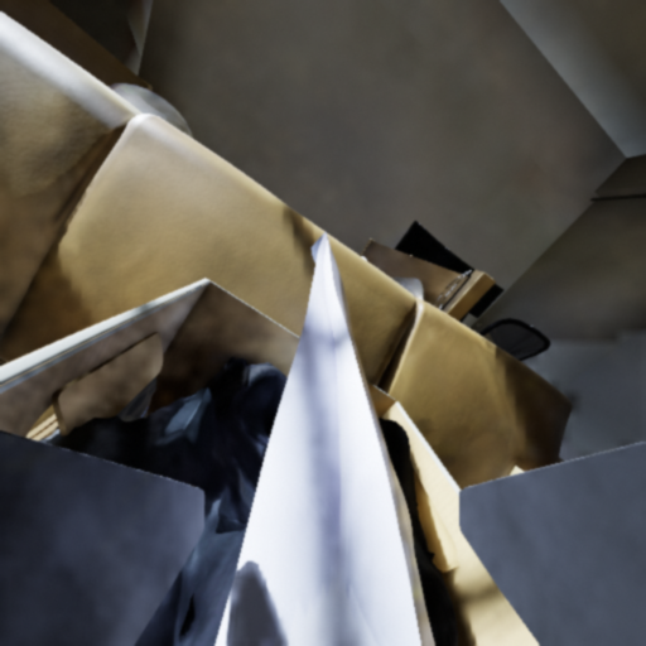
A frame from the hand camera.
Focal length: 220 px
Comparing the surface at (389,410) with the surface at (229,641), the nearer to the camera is the surface at (229,641).
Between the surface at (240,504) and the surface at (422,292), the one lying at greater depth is the surface at (422,292).
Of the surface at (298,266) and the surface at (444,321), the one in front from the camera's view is the surface at (298,266).
